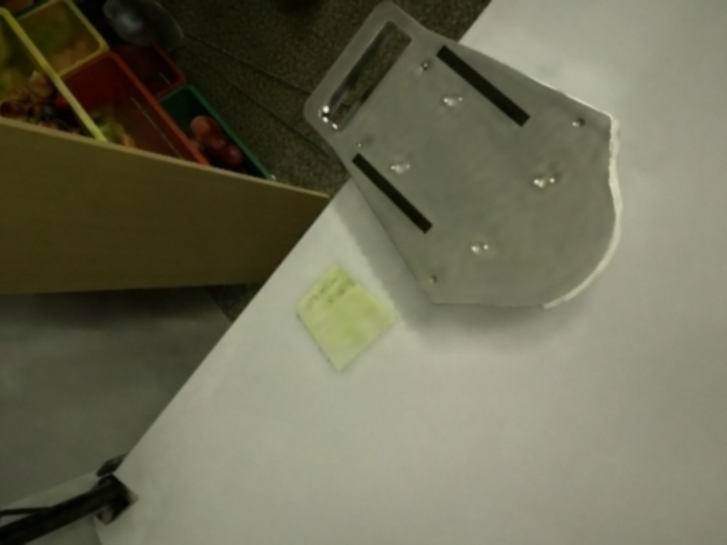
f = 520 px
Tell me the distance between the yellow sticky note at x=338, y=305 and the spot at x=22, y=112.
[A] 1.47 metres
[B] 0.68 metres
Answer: [B] 0.68 metres
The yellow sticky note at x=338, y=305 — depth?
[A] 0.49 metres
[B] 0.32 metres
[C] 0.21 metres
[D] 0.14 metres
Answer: [A] 0.49 metres
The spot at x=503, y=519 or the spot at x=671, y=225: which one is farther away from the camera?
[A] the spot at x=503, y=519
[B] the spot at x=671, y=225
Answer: [A] the spot at x=503, y=519
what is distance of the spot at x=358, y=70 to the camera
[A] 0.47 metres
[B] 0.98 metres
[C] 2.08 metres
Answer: [A] 0.47 metres
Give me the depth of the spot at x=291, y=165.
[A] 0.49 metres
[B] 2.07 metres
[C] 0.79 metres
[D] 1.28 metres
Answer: [D] 1.28 metres
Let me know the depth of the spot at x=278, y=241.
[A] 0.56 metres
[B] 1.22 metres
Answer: [B] 1.22 metres
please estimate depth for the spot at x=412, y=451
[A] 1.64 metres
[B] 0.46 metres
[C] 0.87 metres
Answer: [B] 0.46 metres
